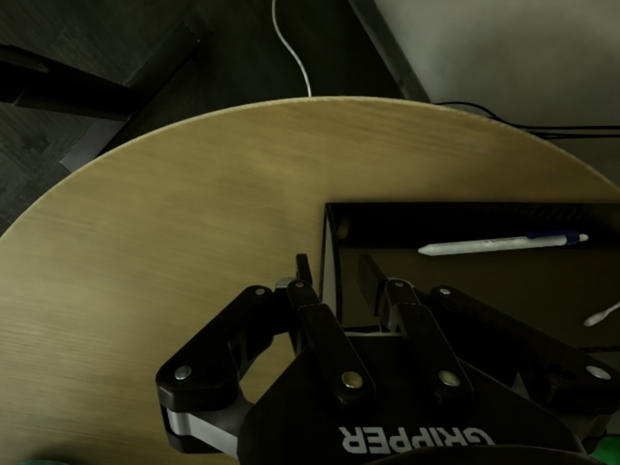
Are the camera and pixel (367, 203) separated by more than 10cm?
yes
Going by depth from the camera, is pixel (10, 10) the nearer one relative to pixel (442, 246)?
no
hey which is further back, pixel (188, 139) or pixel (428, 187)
pixel (428, 187)
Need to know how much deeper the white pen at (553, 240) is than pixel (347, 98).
4.2cm
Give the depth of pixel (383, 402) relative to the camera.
7.2cm
